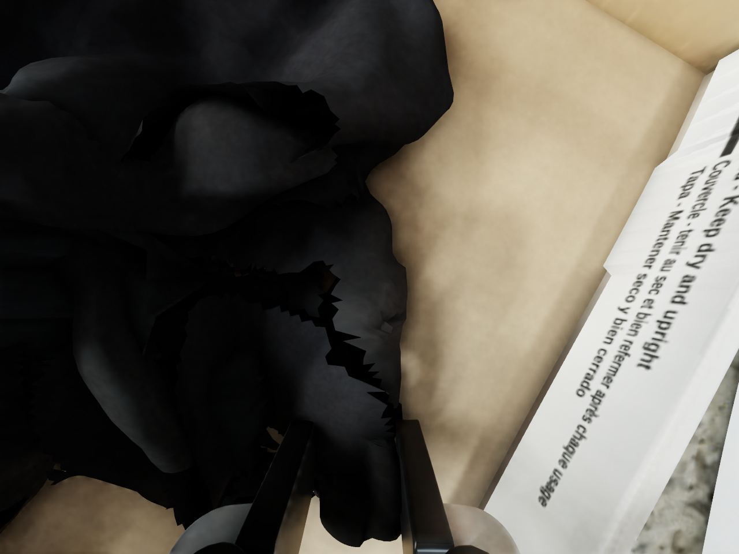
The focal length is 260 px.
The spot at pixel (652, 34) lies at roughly 88 mm from the camera.
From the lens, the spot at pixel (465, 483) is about 92 mm away.
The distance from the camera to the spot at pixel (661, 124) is 90 mm.
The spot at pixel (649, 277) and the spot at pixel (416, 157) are 77 mm apart.
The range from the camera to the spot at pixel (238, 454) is 79 mm.
